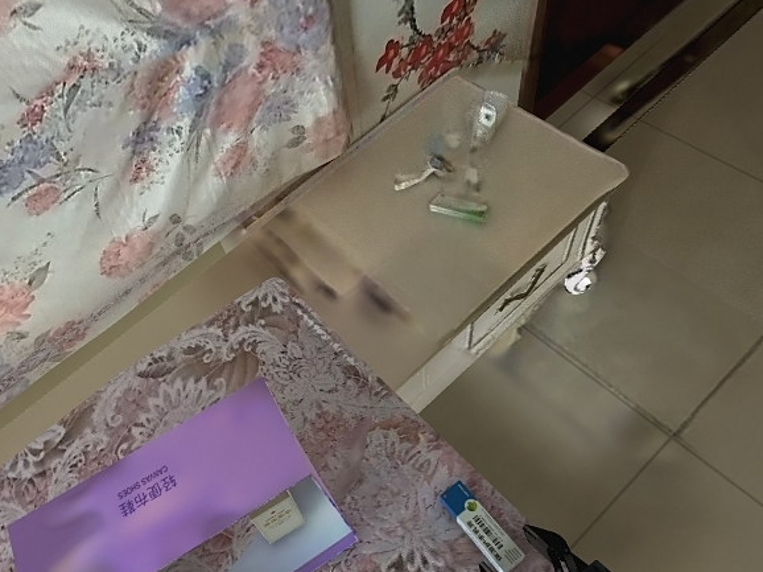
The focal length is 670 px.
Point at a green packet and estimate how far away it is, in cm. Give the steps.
Pixel: (471, 210)
Edges: (431, 201), (487, 213)
Size in the image = √((487 − 431)² + (213 − 201)²) = 57 px
Physical size ≈ 11.3 cm
Distance = focal length × physical size ÷ size in the image = 670 × 11.3 ÷ 57 = 132.8 cm
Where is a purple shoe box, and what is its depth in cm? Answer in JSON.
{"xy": [156, 497], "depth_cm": 65.0}
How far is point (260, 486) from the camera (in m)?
0.630
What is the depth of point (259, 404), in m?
0.685
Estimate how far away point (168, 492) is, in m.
0.650
